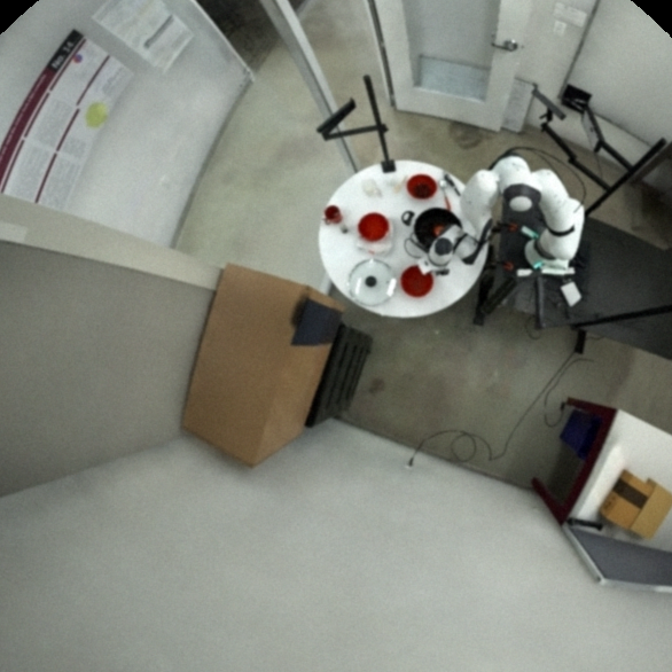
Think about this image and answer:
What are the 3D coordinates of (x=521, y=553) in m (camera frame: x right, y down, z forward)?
(0.832, 0.939, 1.041)

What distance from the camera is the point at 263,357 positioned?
1041 millimetres

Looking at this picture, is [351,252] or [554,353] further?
[554,353]

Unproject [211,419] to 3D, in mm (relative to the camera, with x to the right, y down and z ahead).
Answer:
(-452, 295, 1090)

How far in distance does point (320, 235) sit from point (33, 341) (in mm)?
1468

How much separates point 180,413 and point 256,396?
0.40 metres

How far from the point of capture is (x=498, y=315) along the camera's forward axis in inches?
84.45

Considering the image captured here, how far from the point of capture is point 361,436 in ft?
6.89

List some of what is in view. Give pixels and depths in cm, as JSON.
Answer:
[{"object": "carton", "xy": [234, 399], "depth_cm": 106.6}, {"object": "black slatted container", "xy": [335, 390], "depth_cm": 167.7}, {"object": "parcel", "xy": [657, 509], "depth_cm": 103.7}, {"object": "glass pot lid", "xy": [368, 287], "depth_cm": 162.6}]

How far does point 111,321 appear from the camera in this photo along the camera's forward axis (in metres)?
0.76

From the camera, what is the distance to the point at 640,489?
1095 mm

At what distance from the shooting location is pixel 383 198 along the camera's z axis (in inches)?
65.37

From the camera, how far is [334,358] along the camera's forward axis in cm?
148.5

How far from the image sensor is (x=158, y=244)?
0.83m

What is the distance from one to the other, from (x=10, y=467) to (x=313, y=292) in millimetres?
1046

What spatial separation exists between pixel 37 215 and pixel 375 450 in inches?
77.38

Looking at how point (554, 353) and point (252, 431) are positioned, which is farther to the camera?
point (554, 353)

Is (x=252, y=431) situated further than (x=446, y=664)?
Yes
